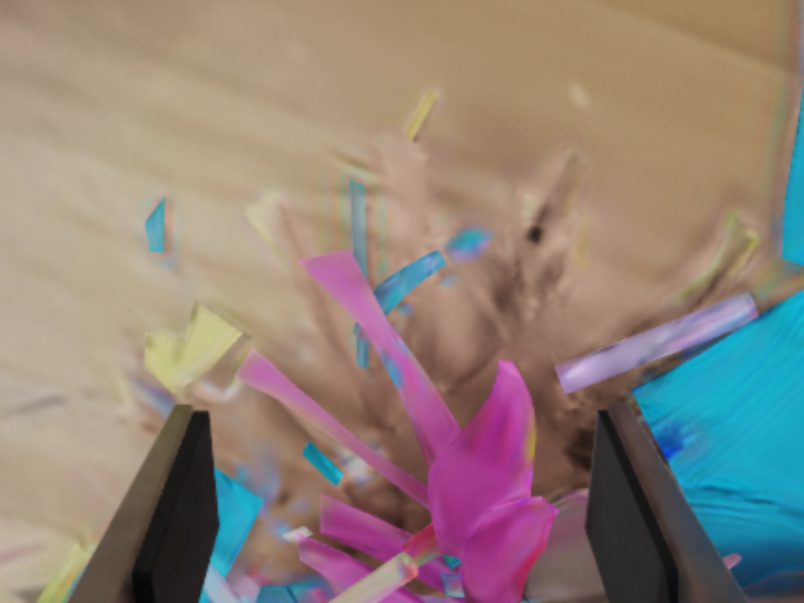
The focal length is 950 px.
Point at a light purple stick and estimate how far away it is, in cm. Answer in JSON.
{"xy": [571, 378], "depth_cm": 19.0}
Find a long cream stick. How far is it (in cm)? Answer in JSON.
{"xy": [367, 596], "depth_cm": 18.7}
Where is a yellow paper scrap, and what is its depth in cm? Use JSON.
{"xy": [180, 363], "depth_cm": 19.5}
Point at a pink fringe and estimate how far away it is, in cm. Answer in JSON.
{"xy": [489, 458], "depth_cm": 19.0}
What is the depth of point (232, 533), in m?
0.213
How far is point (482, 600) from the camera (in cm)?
19.6
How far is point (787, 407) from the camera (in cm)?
19.4
